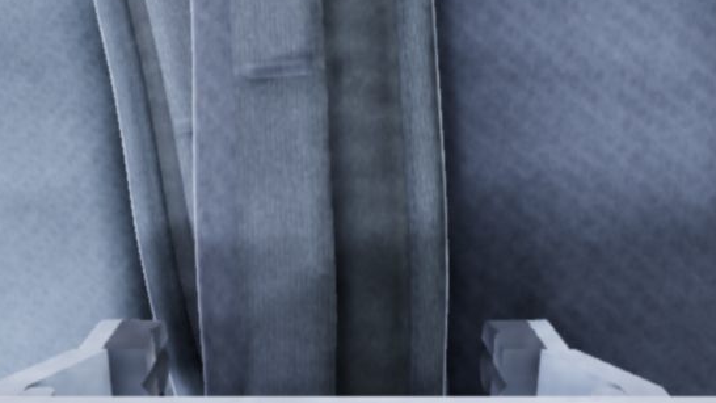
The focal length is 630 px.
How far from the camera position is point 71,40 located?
0.624 ft

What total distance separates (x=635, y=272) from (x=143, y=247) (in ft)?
0.426

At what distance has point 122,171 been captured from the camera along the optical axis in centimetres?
18.9

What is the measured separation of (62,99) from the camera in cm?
18.9

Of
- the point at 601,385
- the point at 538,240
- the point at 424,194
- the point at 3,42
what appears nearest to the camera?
the point at 601,385

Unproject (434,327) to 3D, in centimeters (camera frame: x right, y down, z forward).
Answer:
(1.7, 2.9, 14.4)

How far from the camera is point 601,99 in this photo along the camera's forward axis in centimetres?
16.6

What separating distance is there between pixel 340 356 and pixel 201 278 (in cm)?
3.7

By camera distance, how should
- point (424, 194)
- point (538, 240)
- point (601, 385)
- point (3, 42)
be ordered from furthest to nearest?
1. point (3, 42)
2. point (538, 240)
3. point (424, 194)
4. point (601, 385)

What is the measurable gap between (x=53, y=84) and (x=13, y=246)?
5.1 cm

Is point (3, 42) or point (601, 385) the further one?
point (3, 42)

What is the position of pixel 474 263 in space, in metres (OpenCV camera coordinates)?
(0.032, 0.017, 0.173)

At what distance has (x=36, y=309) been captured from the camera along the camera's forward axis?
18.3 cm

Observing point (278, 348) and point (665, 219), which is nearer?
point (278, 348)

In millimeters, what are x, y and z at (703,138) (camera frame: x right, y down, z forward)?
(85, -16, 159)

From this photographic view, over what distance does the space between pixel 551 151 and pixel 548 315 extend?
0.044 meters

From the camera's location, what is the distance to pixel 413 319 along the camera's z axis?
0.144 m

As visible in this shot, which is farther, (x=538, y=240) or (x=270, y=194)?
(x=538, y=240)

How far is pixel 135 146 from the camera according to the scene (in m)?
0.173

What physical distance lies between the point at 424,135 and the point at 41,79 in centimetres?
12.2

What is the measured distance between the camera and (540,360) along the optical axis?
0.137 meters

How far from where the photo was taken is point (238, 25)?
0.491 feet

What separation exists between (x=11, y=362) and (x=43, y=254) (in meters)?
0.034
